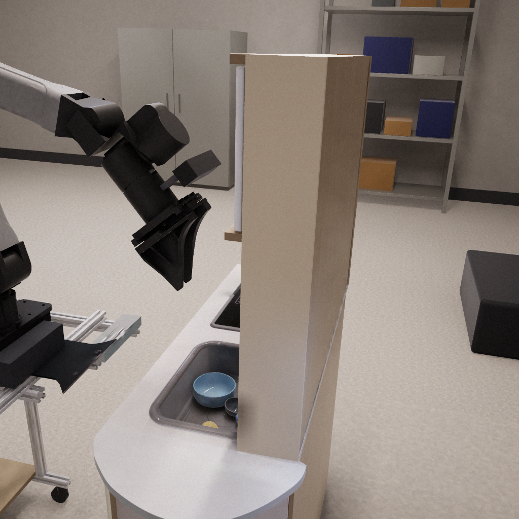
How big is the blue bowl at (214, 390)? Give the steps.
Real span ≈ 6.8 cm
Opposite edges: (193, 389), (235, 389)
Apparent span = 235 - 193 = 42 px
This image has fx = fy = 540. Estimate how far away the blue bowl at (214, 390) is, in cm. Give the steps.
Depth = focal length × real span / apparent span = 540 × 6.8 / 42 = 87.4 cm
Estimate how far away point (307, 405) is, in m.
0.74
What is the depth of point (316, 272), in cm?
65.4
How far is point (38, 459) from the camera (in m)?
1.31
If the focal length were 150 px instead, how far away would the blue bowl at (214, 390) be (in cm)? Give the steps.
Depth = focal length × real span / apparent span = 150 × 6.8 / 42 = 24.3 cm
